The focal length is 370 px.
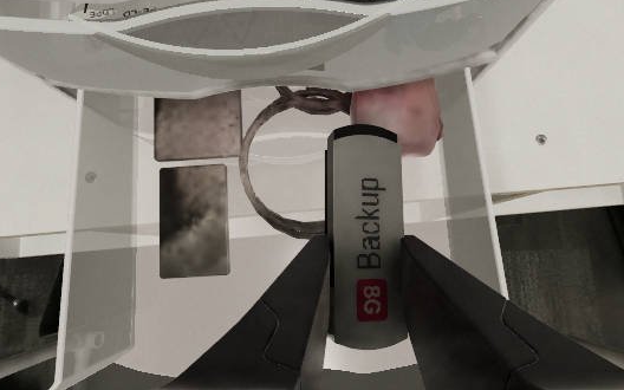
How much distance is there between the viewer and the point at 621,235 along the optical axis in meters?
0.987

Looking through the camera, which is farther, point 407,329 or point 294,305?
point 407,329

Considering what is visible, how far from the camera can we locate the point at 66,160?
0.249 m

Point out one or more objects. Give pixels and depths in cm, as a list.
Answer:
- usb stick (361,287): 8.9 cm

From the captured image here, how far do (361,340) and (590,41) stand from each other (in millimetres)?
280

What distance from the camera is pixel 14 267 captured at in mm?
1035

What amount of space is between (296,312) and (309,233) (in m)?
0.106

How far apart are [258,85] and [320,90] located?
46 mm

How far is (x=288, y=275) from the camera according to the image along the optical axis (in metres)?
0.074

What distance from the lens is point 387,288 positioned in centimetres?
9.1

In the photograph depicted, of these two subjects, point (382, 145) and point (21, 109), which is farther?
point (21, 109)

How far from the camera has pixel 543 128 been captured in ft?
0.791

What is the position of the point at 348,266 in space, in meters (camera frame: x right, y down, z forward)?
(0.009, 0.018, 0.090)

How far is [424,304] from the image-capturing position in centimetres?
7.6

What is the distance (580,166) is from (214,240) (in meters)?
0.235

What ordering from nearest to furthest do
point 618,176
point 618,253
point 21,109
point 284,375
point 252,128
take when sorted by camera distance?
point 284,375 < point 252,128 < point 618,176 < point 21,109 < point 618,253

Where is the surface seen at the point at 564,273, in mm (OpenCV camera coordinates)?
(690, 215, 985)

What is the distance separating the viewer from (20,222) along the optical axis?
244 millimetres
